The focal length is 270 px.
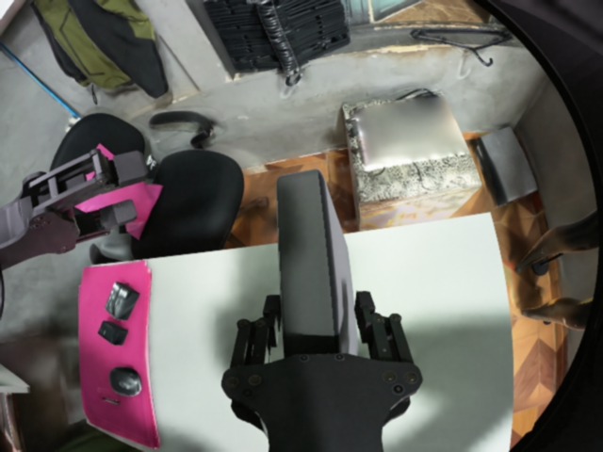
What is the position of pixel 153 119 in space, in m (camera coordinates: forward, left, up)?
(0.875, 0.564, 0.406)

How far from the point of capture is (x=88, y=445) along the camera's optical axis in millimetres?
462

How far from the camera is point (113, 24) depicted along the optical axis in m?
0.455

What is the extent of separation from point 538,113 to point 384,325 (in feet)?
4.429

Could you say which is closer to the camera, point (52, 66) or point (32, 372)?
point (32, 372)

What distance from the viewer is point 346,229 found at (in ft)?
4.002

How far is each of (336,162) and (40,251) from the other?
4.281ft

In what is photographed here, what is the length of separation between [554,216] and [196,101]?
61.77 inches

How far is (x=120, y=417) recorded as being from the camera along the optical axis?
38.1 centimetres

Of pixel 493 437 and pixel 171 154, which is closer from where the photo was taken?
pixel 493 437

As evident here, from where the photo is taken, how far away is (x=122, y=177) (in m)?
0.127

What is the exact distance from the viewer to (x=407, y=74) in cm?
81.9

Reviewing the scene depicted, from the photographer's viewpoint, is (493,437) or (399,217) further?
(399,217)

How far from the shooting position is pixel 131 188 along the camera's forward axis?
882mm

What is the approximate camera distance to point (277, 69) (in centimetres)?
78.9

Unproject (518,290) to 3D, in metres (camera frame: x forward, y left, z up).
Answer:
(0.920, -0.968, -0.288)

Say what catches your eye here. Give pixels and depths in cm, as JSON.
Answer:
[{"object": "jacket", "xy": [110, 18], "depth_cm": 43.8}, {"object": "mannequin legs", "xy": [562, 236], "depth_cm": 60.5}, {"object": "stool", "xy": [424, 150], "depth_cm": 77.8}]

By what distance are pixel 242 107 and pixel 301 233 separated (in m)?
0.938
